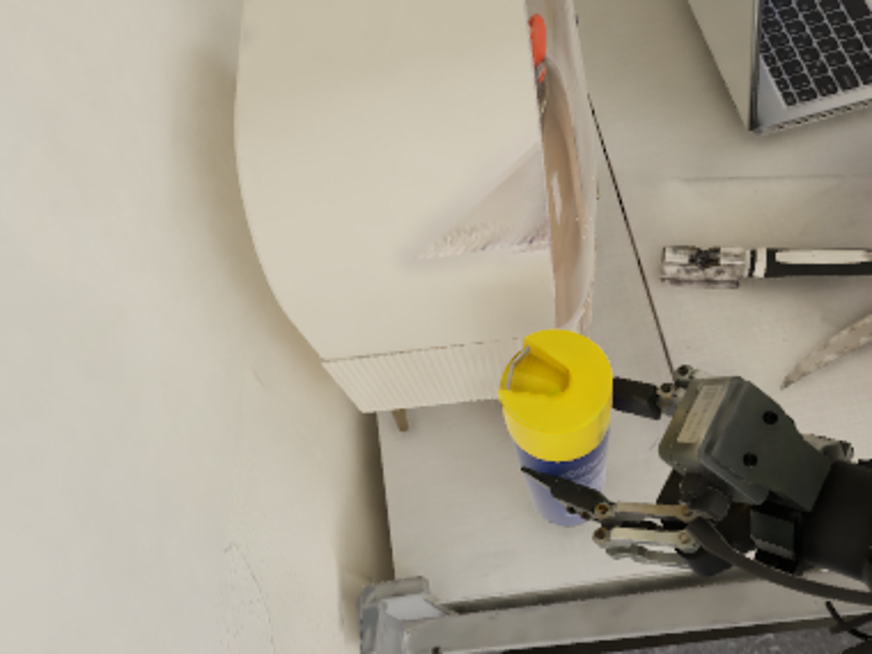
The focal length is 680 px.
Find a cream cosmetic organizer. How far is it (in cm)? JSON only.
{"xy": [402, 237], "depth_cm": 37.1}
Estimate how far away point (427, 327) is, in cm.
43.8
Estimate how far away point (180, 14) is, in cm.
45.8
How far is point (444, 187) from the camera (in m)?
0.354
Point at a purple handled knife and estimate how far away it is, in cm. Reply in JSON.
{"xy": [863, 331], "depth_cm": 56.4}
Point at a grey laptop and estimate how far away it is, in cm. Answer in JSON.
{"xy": [765, 14], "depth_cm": 68.3}
